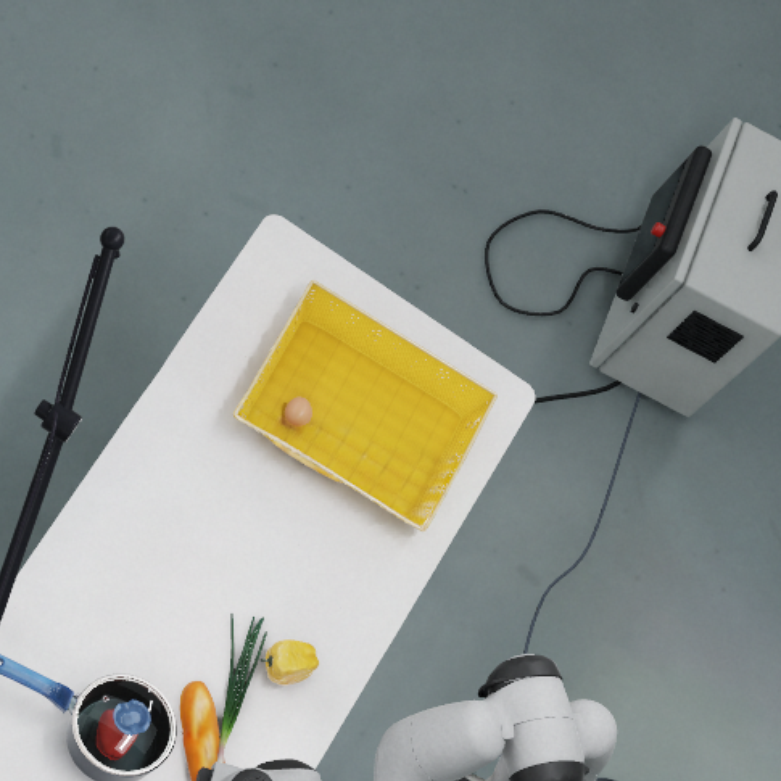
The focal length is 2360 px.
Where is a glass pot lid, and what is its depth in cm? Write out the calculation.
Location: (131, 723)
Edge pixels: (72, 724), (175, 724)
Size in the image = 175 - 72 = 103 px
Physical size: about 17.2 cm
Depth = focal length * physical size / size in the image = 2360 * 17.2 / 103 = 394.1 cm
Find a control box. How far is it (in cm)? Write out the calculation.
Location: (743, 293)
Edge pixels: (592, 366), (716, 135)
Size in the image = sqrt((716 - 592)^2 + (366 - 135)^2) = 262 px
Physical size: about 56.4 cm
Depth = focal length * physical size / size in the image = 2360 * 56.4 / 262 = 508.0 cm
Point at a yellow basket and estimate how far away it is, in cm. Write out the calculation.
Location: (408, 432)
Edge pixels: (270, 349), (463, 461)
Size in the image = sqrt((463 - 270)^2 + (461 - 349)^2) = 223 px
Physical size: about 39.6 cm
Depth = focal length * physical size / size in the image = 2360 * 39.6 / 223 = 419.1 cm
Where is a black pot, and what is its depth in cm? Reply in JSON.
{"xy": [7, 669], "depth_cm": 380.1}
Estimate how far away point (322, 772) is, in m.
4.813
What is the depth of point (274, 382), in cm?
420.9
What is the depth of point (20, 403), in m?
4.929
